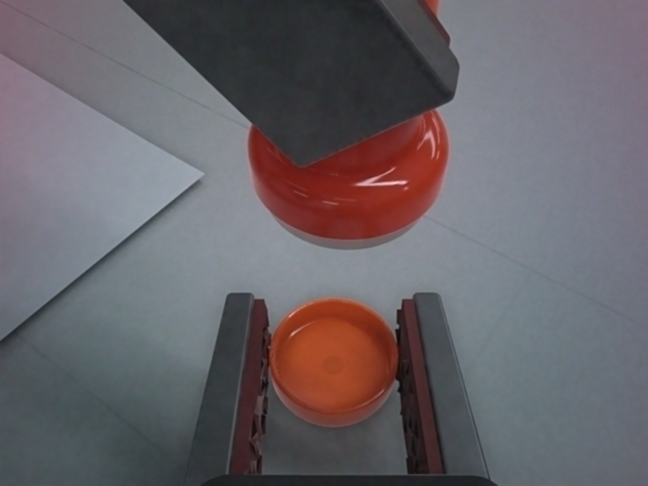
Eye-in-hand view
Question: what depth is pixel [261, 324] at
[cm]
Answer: approximately 11.7 centimeters

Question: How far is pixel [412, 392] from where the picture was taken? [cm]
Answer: approximately 10.5 centimeters

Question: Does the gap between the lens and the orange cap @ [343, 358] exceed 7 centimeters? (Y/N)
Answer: Y

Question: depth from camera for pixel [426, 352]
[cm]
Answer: approximately 11.0 centimeters

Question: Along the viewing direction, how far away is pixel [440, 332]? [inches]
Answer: approximately 4.5 inches

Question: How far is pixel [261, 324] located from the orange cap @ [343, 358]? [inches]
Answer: approximately 0.8 inches

